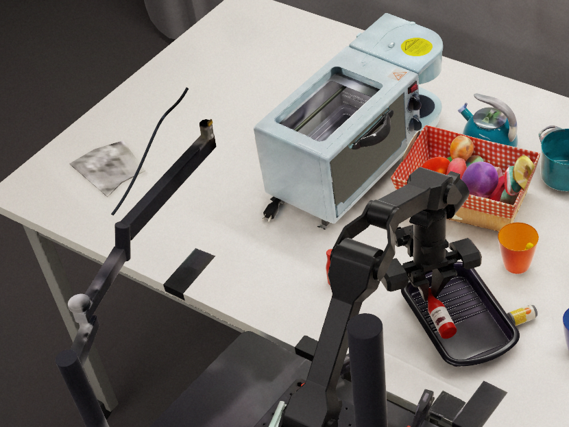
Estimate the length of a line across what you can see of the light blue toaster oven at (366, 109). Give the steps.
Actual size ≈ 48.1 cm
Edges: (271, 195), (442, 42)
Apparent size = √((442 - 271)² + (195 - 42)²) = 229 px
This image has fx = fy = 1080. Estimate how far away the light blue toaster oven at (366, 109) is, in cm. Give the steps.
Distance from the camera = focal length · actual size / apparent size = 1080 · 48.1 / 229 = 226.8 cm
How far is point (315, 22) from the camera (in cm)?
270.2
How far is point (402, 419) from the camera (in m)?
1.874
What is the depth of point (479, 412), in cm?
191.1
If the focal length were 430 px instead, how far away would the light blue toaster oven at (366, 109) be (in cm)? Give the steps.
Distance from the camera = focal length · actual size / apparent size = 430 · 48.1 / 229 = 90.3 cm
